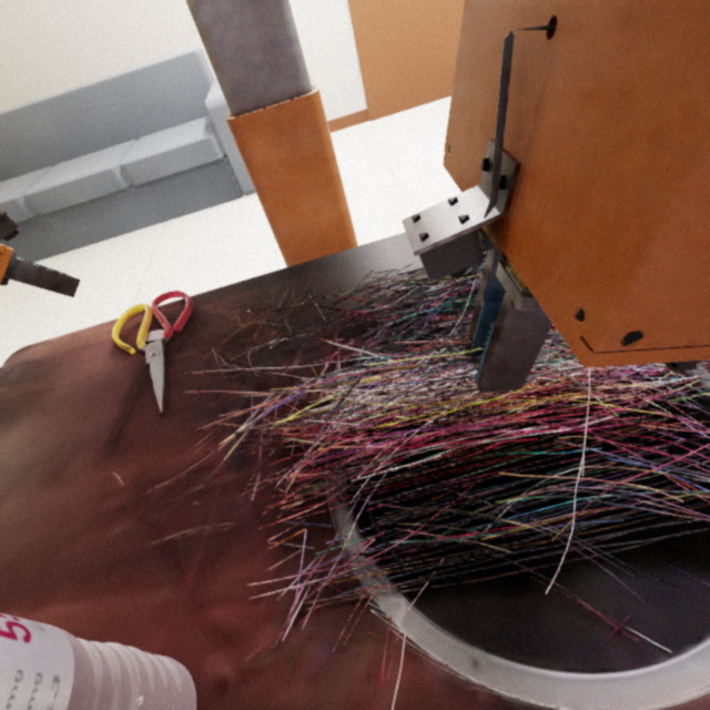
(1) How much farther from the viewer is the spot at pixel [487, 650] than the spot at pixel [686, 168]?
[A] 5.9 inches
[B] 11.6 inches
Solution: A
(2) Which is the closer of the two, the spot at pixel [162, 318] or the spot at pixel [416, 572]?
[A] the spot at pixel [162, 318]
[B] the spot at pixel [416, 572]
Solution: B
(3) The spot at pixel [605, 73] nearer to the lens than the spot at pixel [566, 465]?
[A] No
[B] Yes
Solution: B
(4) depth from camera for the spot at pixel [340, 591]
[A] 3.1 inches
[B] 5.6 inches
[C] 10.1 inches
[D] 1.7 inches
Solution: C
